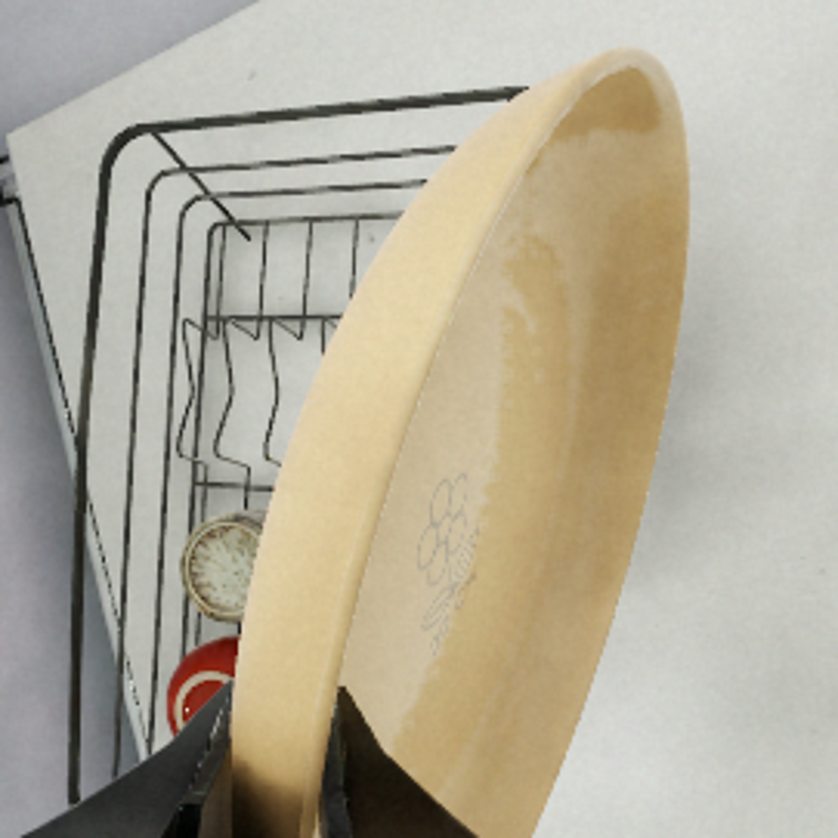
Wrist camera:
Where does the dark wire dish rack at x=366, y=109 sit laterally compared with the fingertips, in cm? Use signs: + is right. +2.4
Along the approach direction, how far is the dark wire dish rack past the fingertips, in cm? 35.6
